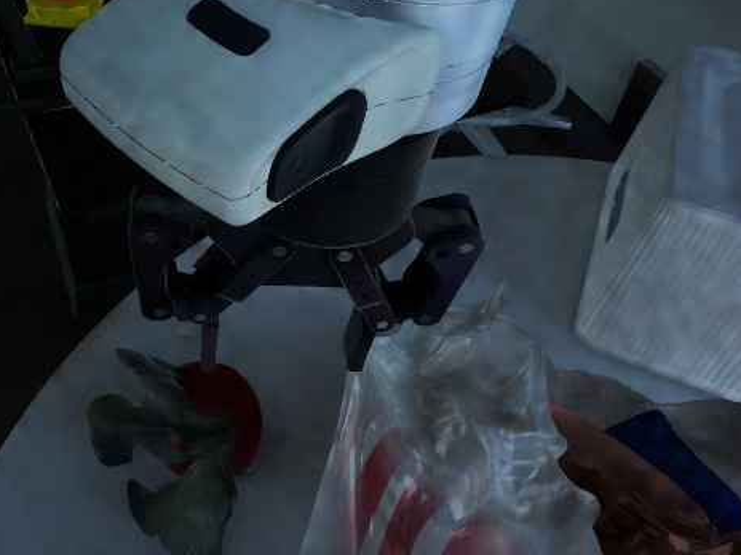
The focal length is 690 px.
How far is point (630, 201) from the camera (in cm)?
60.6
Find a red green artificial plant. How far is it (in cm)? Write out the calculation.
Location: (171, 425)
Endpoints: (87, 419), (243, 475)
Apparent span = √((243 − 87)² + (475 − 419)²) = 166 px
Physical span ≈ 11.3 cm
Distance from the camera = focal length × physical span ÷ apparent span = 690 × 11.3 ÷ 166 = 47.0 cm
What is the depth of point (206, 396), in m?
0.467
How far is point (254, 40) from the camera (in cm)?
16.0
